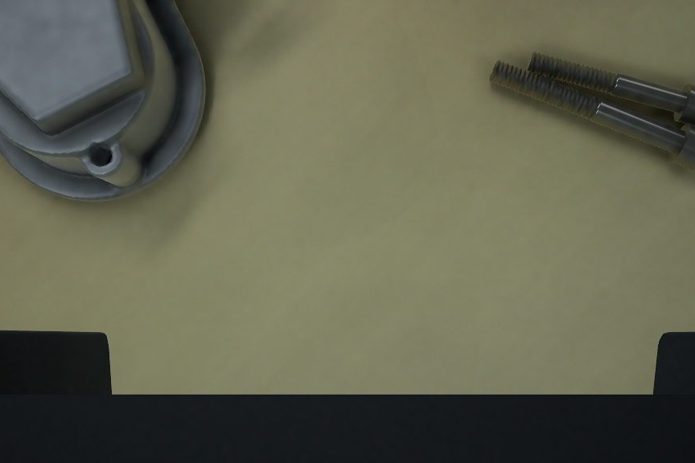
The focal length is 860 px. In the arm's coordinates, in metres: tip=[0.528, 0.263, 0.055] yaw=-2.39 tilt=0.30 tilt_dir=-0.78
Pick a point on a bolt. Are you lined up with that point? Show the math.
Bolt: pixel (694, 111)
Going straight down, the gripper lands at: (357, 335)
Gap right in the picture ≈ 0.073 m
Gap up in the picture ≈ 0.049 m
Picture right, in the arm's axes = (cos(yaw), sin(yaw)) = (cos(-2.39), sin(-2.39)) = (-0.731, -0.683)
Picture up, in the arm's axes = (-sin(yaw), cos(yaw)) = (0.683, -0.731)
Move = gap right × picture right + gap up × picture up = 0.073 × (-0.731, -0.683) + 0.049 × (0.683, -0.731) = (-0.020, -0.086) m
Target = tip + move = (0.528, 0.263) + (-0.020, -0.086) = (0.508, 0.177) m
Length of the move = √((-0.020)² + (-0.086)²) = 0.088 m
Lined up (within 0.02 m)? 0.088 ≥ 0.02, so no
